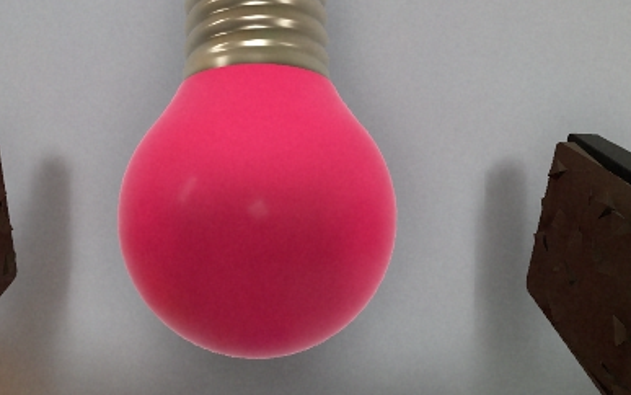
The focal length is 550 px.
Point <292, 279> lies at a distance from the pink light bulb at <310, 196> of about 1 cm.
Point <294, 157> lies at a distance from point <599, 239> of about 4 cm.
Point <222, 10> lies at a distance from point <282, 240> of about 4 cm.
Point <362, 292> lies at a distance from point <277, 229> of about 2 cm.
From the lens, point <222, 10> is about 8 cm away.
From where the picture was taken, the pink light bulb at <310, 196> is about 7 cm away.
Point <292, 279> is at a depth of 7 cm.
